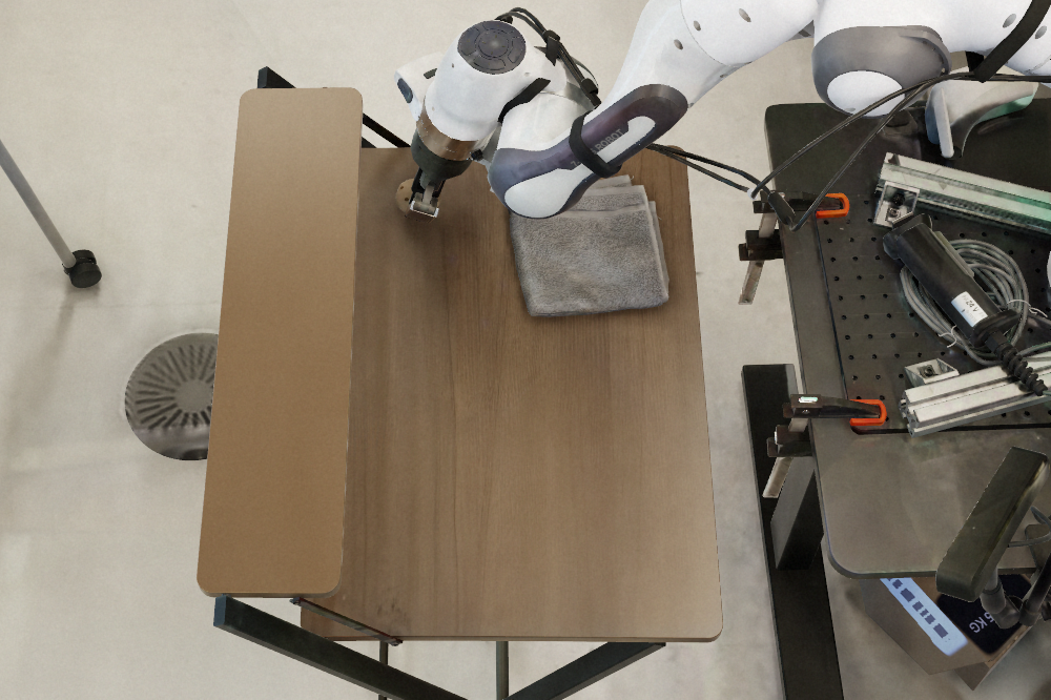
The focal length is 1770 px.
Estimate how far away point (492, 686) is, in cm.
256.2
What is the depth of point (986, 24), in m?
1.572
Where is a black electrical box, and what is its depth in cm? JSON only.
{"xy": [984, 315], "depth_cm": 190.3}
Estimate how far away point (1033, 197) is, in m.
2.004
